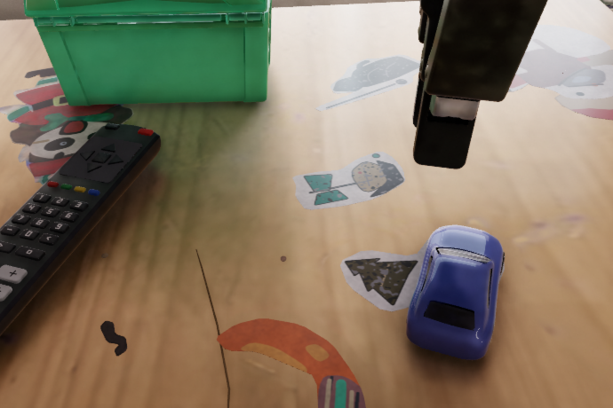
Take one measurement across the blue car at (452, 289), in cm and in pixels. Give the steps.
Physical size ≈ 3.1 cm
Opposite edges: (417, 281), (496, 300)
Apparent size = √((496 - 417)² + (300 - 281)²) = 81 px
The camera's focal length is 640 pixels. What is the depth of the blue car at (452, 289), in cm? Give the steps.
Distance from the camera = focal length · physical size / apparent size = 640 · 3.1 / 81 = 24.5 cm
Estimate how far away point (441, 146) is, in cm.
26.2
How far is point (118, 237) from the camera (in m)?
0.310
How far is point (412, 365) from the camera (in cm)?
24.5
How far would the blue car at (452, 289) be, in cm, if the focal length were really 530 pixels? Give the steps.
Distance from the camera = focal length · physical size / apparent size = 530 · 3.1 / 81 = 20.3 cm
